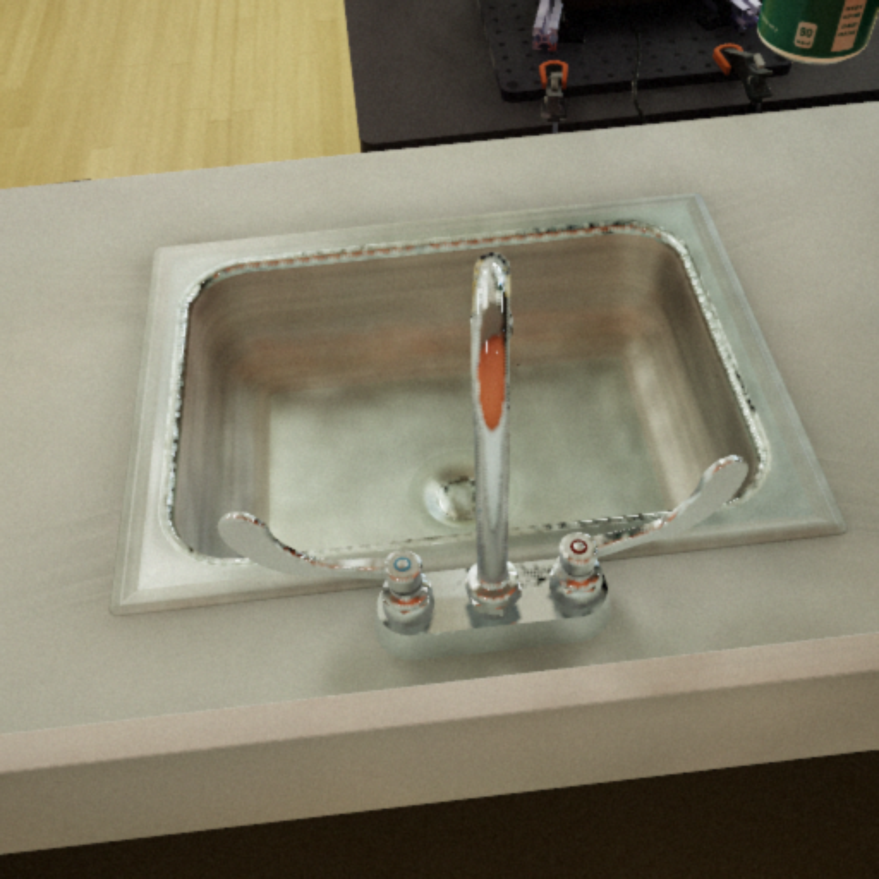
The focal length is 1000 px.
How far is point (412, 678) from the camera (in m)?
0.606
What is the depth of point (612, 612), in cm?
62.8
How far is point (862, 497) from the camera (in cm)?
67.4
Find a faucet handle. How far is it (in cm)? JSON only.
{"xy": [586, 553], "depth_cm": 57.9}
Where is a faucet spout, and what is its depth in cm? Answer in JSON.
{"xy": [490, 268], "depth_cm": 47.1}
